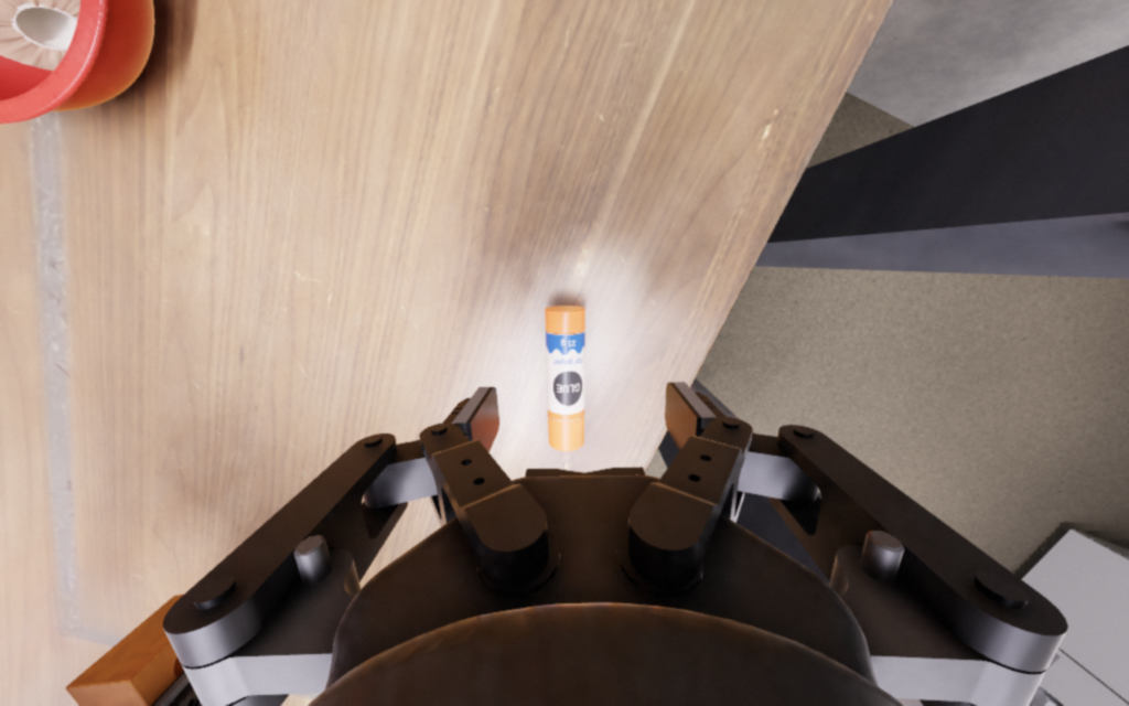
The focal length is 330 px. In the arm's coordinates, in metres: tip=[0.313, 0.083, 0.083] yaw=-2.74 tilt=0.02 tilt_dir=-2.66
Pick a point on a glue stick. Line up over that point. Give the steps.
Glue stick: pixel (558, 345)
Spot straight below the gripper: (576, 356)
Offset right in the picture ≈ -0.012 m
Offset up in the picture ≈ 0.008 m
Picture right, in the arm's axes = (cos(yaw), sin(yaw)) = (cos(-2.74), sin(-2.74)) = (-0.920, -0.391)
Picture up, in the arm's axes = (-sin(yaw), cos(yaw)) = (0.391, -0.920)
Move = offset right × picture right + offset up × picture up = -0.012 × (-0.920, -0.391) + 0.008 × (0.391, -0.920) = (0.014, -0.003) m
Target = tip + move = (0.313, 0.083) + (0.014, -0.003) = (0.327, 0.080) m
Length of the move = √(0.014² + (-0.003)²) = 0.014 m
Lined up before moving (within 0.02 m)? 0.014 < 0.02, so yes
